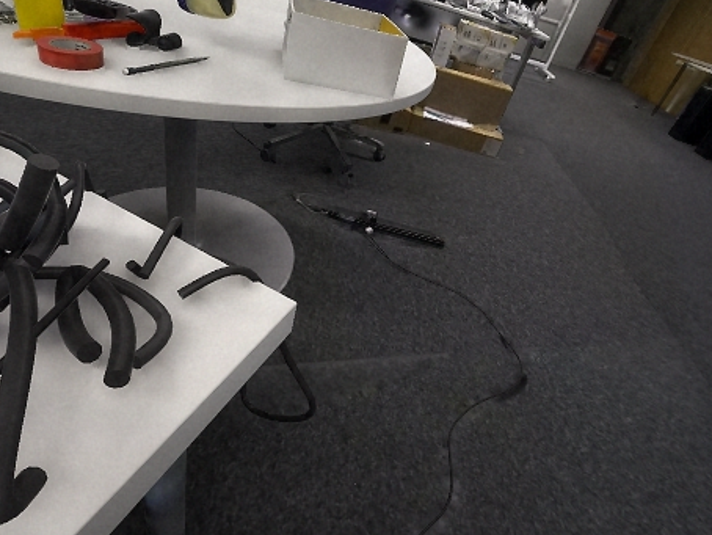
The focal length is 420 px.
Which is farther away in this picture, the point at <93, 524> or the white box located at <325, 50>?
The white box located at <325, 50>.
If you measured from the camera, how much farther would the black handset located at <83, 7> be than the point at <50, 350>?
Roughly 33.2cm.
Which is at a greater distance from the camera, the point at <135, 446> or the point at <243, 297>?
The point at <243, 297>.
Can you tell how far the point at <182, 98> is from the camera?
Roughly 49.1cm.
